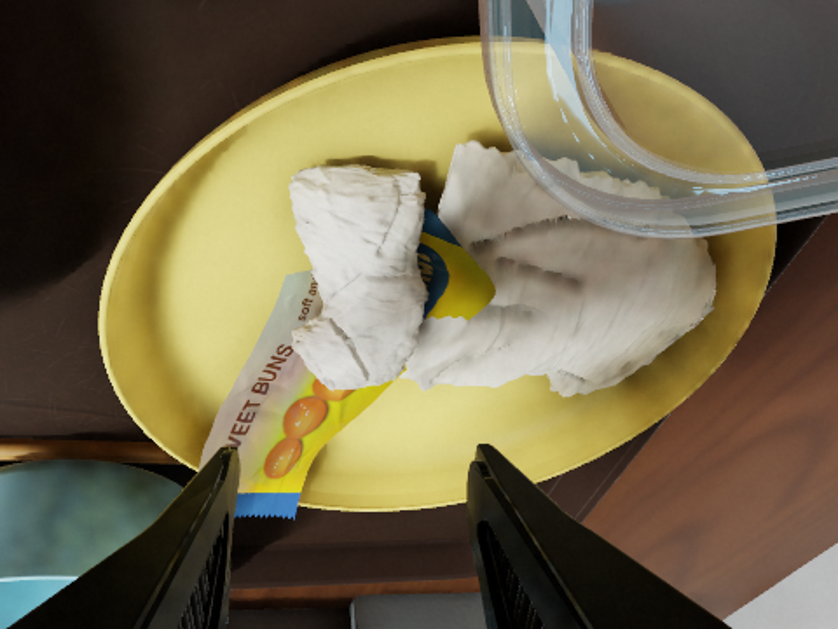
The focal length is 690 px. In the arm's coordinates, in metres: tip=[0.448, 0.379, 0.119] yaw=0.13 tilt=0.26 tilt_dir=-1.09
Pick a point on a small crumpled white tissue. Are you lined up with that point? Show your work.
Small crumpled white tissue: pixel (377, 275)
Where the gripper would land: (323, 270)
Offset right in the image ≈ 0.014 m
Offset up in the image ≈ -0.001 m
Image right, in the arm's axes = (cos(yaw), sin(yaw)) = (cos(0.13), sin(0.13)) = (0.992, 0.130)
Image up, in the arm's axes = (-sin(yaw), cos(yaw)) = (-0.130, 0.992)
Move = offset right × image right + offset up × image up = 0.014 × (0.992, 0.130) + (-0.001) × (-0.130, 0.992) = (0.014, 0.001) m
Target = tip + move = (0.448, 0.379) + (0.014, 0.001) = (0.462, 0.380) m
Length of the move = √(0.014² + 0.001²) = 0.014 m
Lined up (within 0.02 m)? 0.014 < 0.02, so yes
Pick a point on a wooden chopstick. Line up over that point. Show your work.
Wooden chopstick: pixel (46, 449)
Where the gripper would land: (323, 270)
Offset right in the image ≈ -0.100 m
Offset up in the image ≈ -0.090 m
Image right, in the arm's axes = (cos(yaw), sin(yaw)) = (cos(0.13), sin(0.13)) = (0.992, 0.130)
Image up, in the arm's axes = (-sin(yaw), cos(yaw)) = (-0.130, 0.992)
Move = offset right × image right + offset up × image up = -0.100 × (0.992, 0.130) + (-0.090) × (-0.130, 0.992) = (-0.088, -0.102) m
Target = tip + move = (0.448, 0.379) + (-0.088, -0.102) = (0.360, 0.277) m
Length of the move = √((-0.088)² + (-0.102)²) = 0.135 m
Already lined up (within 0.02 m)? 0.135 ≥ 0.02, so no
